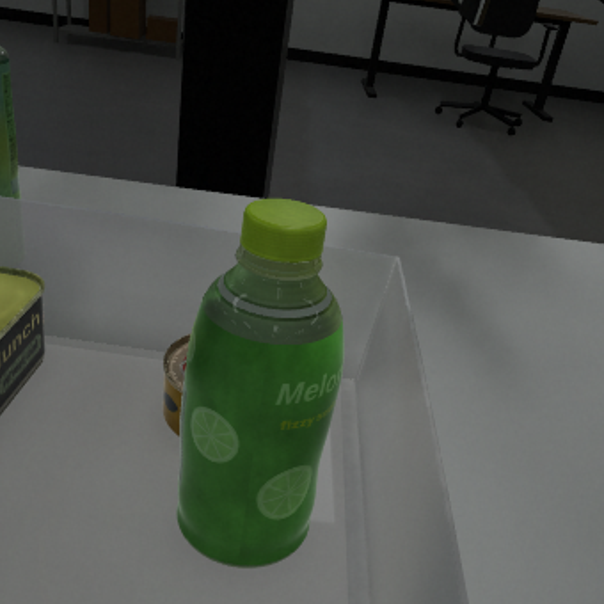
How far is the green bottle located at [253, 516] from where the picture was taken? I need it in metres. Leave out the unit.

0.278

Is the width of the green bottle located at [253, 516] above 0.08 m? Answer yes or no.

No.

